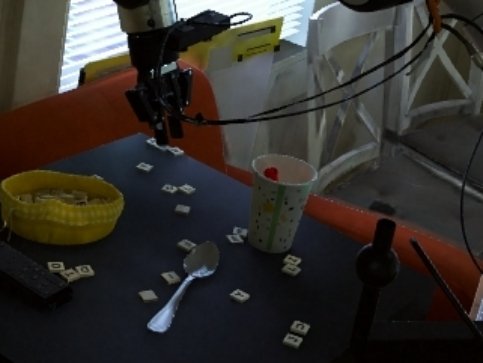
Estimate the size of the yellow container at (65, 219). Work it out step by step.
True size ≈ 15.0 cm
Edges: (1, 203), (120, 213)
Apparent size = √((120 − 1)² + (213 − 203)²) = 119 px
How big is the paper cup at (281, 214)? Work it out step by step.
True size ≈ 13.2 cm
Edges: (280, 252), (285, 155)
Apparent size = √((285 − 280)² + (252 − 155)²) = 97 px
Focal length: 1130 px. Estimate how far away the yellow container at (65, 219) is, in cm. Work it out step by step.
Distance from the camera = focal length × true size / apparent size = 1130 × 15.0 / 119 = 142.4 cm
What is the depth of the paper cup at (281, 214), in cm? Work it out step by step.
Distance from the camera = focal length × true size / apparent size = 1130 × 13.2 / 97 = 153.8 cm
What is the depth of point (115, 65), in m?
2.111
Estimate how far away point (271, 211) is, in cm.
149.2
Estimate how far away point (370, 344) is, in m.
0.711
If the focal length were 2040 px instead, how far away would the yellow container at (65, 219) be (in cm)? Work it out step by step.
Distance from the camera = focal length × true size / apparent size = 2040 × 15.0 / 119 = 257.1 cm
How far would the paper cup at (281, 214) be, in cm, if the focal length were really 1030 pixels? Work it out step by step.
Distance from the camera = focal length × true size / apparent size = 1030 × 13.2 / 97 = 140.2 cm
